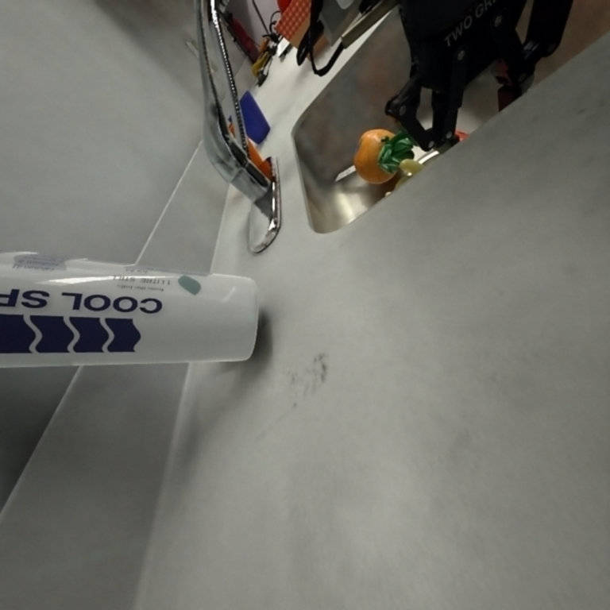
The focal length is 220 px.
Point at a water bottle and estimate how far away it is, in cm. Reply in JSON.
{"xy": [103, 303], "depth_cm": 13.0}
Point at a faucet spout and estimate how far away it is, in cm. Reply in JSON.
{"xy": [217, 36], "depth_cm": 30.2}
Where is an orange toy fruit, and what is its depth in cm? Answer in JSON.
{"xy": [378, 168], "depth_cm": 35.9}
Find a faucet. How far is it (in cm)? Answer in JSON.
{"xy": [228, 149], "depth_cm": 28.1}
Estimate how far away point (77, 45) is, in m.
0.410
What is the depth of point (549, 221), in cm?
9.6
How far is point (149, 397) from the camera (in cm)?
22.8
